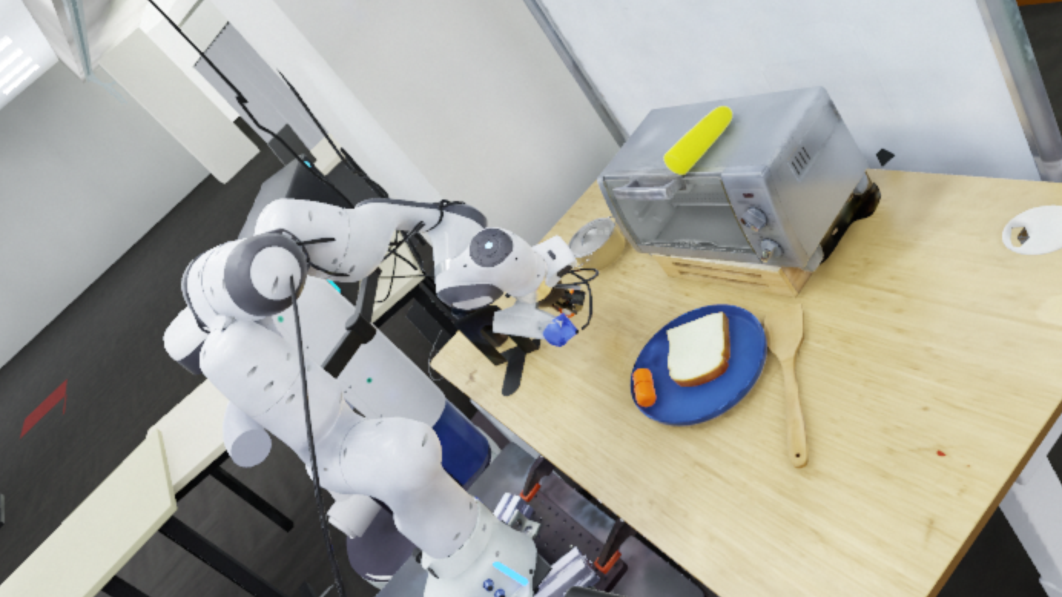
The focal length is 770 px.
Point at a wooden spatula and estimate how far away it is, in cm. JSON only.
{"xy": [788, 343], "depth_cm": 118.4}
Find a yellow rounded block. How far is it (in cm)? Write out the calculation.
Pixel: (703, 131)
Opposite edges: (670, 168), (730, 108)
Apparent span = √((730 − 670)² + (168 − 108)²) = 85 px
Real span ≈ 14.4 cm
Depth = focal length × real span / apparent span = 770 × 14.4 / 85 = 130.4 cm
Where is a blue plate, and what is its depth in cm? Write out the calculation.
Pixel: (700, 398)
Opposite edges: (648, 417), (751, 313)
Apparent span = √((751 − 648)² + (417 − 313)²) = 146 px
Real span ≈ 24.3 cm
Depth = focal length × real span / apparent span = 770 × 24.3 / 146 = 128.2 cm
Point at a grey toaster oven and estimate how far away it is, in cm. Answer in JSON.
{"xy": [748, 180], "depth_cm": 114.5}
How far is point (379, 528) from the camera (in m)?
2.349
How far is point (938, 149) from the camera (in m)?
1.297
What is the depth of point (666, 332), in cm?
137.6
